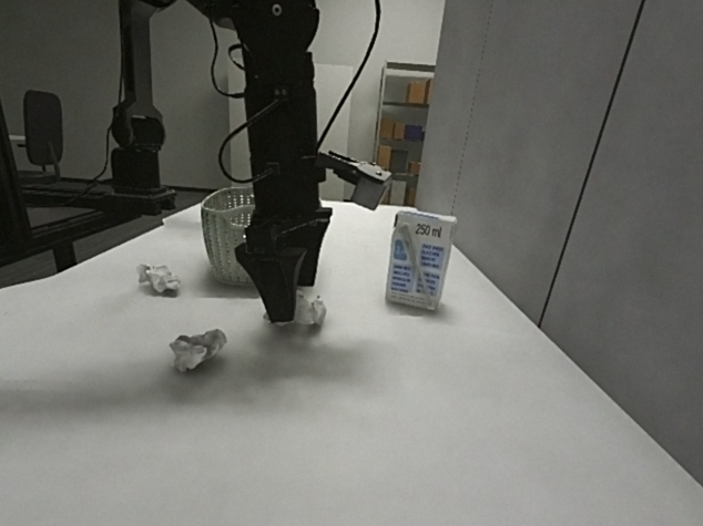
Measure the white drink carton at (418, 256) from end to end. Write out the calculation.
True span: about 10.9 cm
Opposite edges: (409, 304), (428, 212)
Apparent span = sqrt((428 - 409)^2 + (304 - 212)^2) = 94 px
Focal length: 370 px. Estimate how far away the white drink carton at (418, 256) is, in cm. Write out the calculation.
Distance from the camera = focal length * true span / apparent span = 370 * 10.9 / 94 = 42.9 cm
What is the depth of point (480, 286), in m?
0.53
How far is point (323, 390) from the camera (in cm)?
28.3
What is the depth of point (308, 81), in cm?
27.4
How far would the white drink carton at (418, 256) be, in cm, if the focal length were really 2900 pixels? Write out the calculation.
Distance from the camera = focal length * true span / apparent span = 2900 * 10.9 / 94 = 336.3 cm
